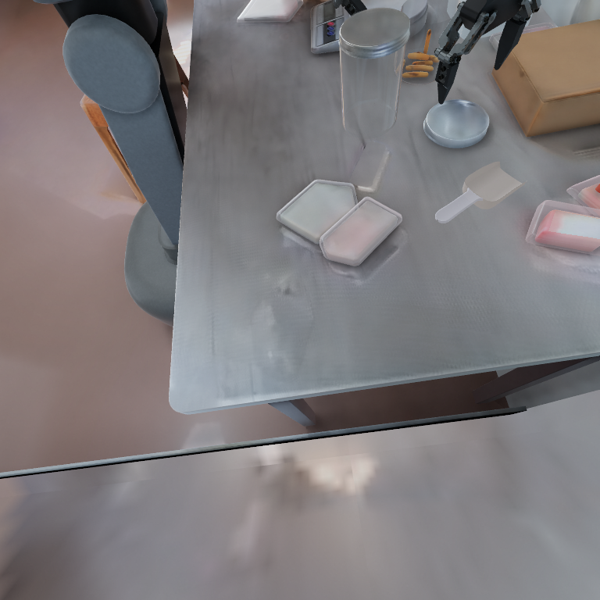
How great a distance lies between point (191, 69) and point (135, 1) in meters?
0.154

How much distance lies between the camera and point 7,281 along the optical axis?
150.3 centimetres

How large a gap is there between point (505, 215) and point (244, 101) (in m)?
0.493

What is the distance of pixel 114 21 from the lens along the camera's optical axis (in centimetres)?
52.1

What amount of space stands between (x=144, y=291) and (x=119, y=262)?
49.1 centimetres

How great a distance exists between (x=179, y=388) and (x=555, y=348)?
0.443 meters

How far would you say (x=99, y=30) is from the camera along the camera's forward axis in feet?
1.669

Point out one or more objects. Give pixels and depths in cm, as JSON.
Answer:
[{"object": "small pink pack", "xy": [563, 231], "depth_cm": 41.1}, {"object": "plastic scoop", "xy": [491, 189], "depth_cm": 47.8}, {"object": "clear jar", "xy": [369, 97], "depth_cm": 48.8}, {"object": "pale flat package", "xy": [335, 198], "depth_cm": 49.1}]

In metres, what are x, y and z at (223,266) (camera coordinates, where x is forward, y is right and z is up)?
(0.487, -0.111, 0.049)

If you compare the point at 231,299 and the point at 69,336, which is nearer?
the point at 231,299

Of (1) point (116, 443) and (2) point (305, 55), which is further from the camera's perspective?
(1) point (116, 443)

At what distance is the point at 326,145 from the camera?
558 mm

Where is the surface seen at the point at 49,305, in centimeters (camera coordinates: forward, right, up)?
(142.0, -105.0, -2.1)

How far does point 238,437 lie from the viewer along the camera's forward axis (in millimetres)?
1100

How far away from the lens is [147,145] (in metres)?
0.720

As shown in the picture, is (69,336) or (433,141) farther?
(69,336)

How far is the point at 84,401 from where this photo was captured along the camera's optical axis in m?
1.222

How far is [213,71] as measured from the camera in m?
0.686
